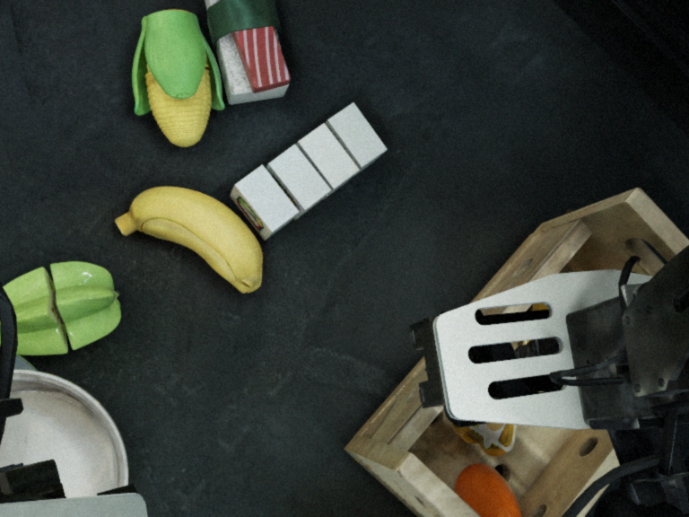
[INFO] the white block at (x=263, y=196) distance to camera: 0.487 meters
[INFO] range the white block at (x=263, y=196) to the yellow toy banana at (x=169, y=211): 0.054 meters
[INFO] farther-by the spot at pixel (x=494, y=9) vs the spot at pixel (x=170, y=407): 0.076 meters
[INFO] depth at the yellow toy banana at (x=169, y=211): 0.480 meters
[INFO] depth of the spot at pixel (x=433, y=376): 0.328 meters
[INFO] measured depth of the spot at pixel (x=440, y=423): 0.520 meters
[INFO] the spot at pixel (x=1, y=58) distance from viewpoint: 0.500 meters
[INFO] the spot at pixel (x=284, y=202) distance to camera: 0.489 meters
